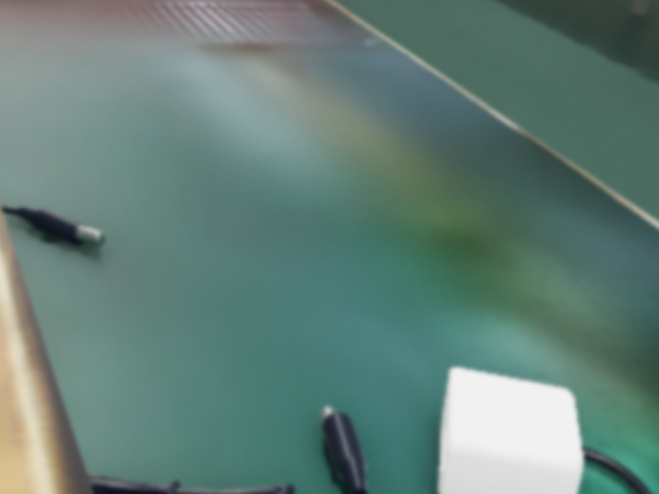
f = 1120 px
**From this vantage point, how far off is the black power cord @ [621, 471]? No need to be exact.**
around 31 cm

**Which lies at the greater depth: the spot at pixel [189, 3] or the white block @ [496, 415]?**
the spot at pixel [189, 3]

**From the camera, how far is the spot at pixel [84, 310]? No need to be exact.**
around 38 cm

**Which sits in front relative to the camera, the spot at pixel [1, 102] or the spot at pixel [7, 291]?**
the spot at pixel [7, 291]

**Farther one, the spot at pixel [162, 434] or the spot at pixel [346, 342]?**
the spot at pixel [346, 342]

**Tell me the distance from the camera to the spot at pixel [557, 413]. No need to be exact.**
around 32 cm

